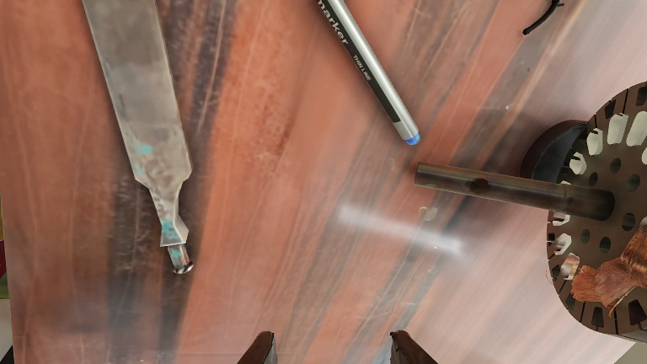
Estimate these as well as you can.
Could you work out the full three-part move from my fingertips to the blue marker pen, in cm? right by 1.3 / up by 10.3 / forward by 7.0
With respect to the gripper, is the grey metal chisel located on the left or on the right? left
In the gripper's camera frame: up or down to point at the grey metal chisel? up
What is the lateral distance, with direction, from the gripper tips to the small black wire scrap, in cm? right by 12.1
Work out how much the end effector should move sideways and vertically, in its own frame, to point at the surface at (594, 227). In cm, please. right by 14.5 / up by 1.3
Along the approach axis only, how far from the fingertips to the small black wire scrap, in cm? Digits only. 10.0
